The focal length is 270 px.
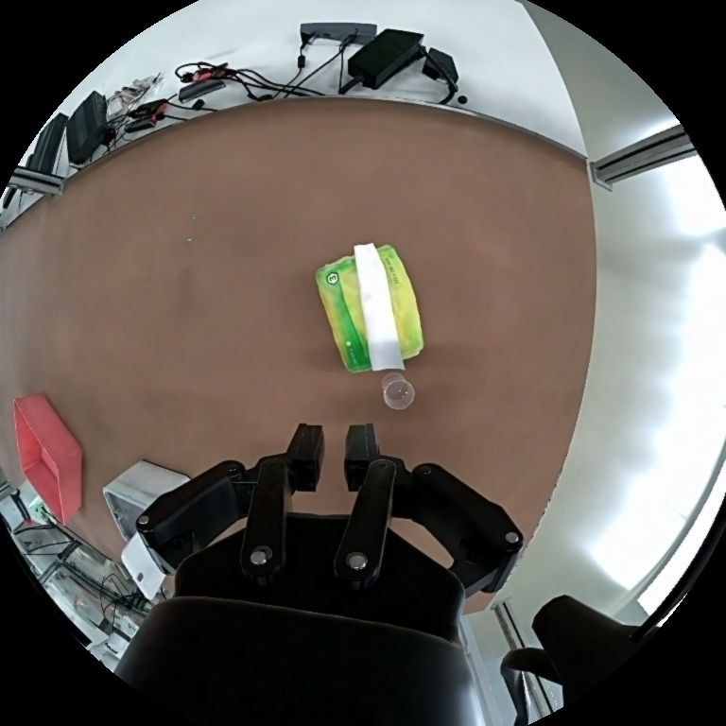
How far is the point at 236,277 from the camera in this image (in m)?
0.345

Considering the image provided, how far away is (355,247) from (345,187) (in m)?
0.150

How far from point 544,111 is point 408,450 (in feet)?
2.349

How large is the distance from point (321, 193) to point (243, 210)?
4.54 inches

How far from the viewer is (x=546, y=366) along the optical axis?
386 mm

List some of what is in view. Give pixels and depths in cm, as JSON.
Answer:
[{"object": "red box", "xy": [68, 451], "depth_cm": 34.8}]

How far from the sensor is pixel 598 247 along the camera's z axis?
40.62 inches

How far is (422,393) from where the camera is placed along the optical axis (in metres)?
0.387

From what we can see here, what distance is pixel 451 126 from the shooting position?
30.3 centimetres

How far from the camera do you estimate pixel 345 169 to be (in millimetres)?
319

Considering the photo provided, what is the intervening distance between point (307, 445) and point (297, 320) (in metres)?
0.250

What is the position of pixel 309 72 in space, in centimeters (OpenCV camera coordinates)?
(-9.4, -51.0, 27.9)

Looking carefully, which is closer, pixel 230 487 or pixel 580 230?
pixel 230 487

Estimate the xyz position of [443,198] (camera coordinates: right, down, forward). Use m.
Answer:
(0.115, -0.235, 0.331)

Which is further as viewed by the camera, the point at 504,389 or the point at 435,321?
the point at 504,389

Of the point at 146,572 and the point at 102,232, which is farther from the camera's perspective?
the point at 102,232

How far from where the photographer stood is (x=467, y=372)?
383 mm

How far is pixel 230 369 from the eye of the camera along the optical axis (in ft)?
1.215
